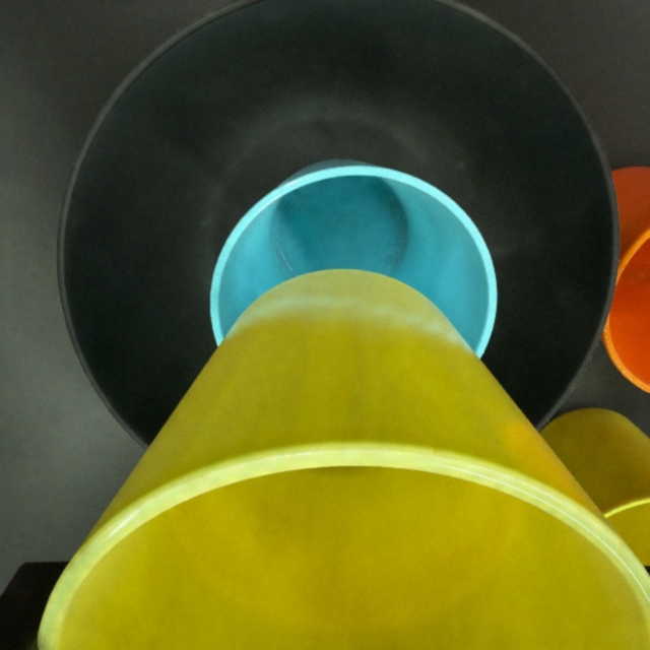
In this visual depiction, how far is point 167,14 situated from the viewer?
0.843 feet

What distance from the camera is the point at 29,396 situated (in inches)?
13.08

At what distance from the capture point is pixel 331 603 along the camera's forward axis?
0.133 m

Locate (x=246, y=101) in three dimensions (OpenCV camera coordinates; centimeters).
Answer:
(-2.7, -7.7, 22.7)

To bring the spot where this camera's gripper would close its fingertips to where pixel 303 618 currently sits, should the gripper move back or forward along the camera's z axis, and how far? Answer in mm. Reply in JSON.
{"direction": "forward", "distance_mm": 29}

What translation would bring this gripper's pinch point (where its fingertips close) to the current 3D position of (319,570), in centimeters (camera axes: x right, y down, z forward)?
(-0.5, 1.4, 3.9)

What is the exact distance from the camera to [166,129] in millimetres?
216

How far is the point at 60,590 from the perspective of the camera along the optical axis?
0.073m

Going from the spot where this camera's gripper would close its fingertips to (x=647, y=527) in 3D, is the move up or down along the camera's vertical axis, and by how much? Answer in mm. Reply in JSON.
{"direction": "down", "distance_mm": 61}

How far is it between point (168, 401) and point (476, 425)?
17.9 cm

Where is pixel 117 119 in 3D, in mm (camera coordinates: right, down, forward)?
(-59, -58, 186)

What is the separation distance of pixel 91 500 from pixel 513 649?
301 millimetres

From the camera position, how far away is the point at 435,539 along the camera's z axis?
13.8cm

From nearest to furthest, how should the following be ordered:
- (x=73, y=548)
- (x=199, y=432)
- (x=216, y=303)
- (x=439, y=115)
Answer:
(x=199, y=432) → (x=216, y=303) → (x=439, y=115) → (x=73, y=548)

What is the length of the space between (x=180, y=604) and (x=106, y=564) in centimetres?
2.9

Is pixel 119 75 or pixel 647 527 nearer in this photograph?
pixel 119 75

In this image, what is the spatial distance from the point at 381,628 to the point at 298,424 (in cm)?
7.6

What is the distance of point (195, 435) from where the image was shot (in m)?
0.077

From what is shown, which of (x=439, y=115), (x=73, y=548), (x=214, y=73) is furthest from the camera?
(x=73, y=548)

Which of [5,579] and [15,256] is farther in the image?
[5,579]

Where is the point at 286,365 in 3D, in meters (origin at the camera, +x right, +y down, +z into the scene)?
(-0.005, 0.005, 0.088)

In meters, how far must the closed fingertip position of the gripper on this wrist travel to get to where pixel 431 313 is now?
0.049

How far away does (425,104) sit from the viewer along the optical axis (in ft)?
0.754

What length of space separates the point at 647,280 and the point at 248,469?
0.278 m

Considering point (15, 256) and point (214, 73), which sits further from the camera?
point (15, 256)

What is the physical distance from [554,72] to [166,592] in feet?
0.519

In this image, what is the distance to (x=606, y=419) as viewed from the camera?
31.4 centimetres
